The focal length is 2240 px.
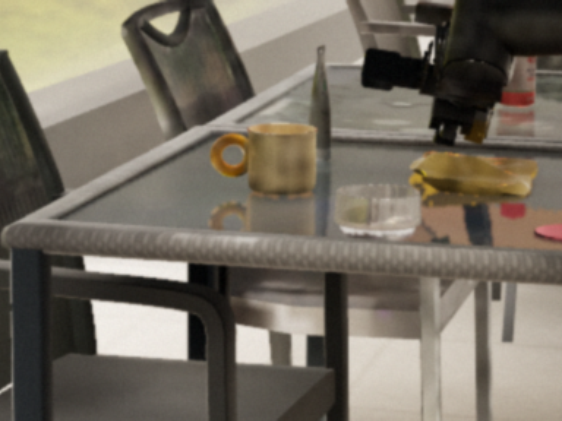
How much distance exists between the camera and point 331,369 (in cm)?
334.8

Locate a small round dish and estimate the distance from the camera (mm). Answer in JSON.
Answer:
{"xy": [373, 202], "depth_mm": 2744}

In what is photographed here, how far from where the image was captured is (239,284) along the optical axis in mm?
3876

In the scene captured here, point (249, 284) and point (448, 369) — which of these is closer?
point (249, 284)

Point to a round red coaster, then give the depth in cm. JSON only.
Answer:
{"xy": [556, 231], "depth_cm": 274.1}

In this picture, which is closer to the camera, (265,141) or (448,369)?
(265,141)

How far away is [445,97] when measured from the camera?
9.358 feet

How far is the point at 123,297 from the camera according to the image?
2828 millimetres

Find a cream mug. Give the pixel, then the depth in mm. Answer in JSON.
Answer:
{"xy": [280, 158], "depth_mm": 2952}

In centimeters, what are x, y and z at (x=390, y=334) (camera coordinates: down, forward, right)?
(20.6, 372.7, 18.1)

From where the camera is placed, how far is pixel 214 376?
2.813m

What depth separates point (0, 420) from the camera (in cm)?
305.7

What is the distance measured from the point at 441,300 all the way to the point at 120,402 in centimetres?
79.6

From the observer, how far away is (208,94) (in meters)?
4.072

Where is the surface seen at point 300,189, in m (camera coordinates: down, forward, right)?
(-0.028, 2.968, 0.026)

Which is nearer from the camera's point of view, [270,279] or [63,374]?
[63,374]

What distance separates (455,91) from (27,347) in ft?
2.007

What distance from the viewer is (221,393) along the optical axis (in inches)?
110.83

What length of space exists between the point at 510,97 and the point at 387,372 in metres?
1.198

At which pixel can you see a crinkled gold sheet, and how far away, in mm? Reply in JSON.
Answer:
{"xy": [515, 183], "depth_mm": 3012}

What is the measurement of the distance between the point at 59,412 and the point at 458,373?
1839 millimetres
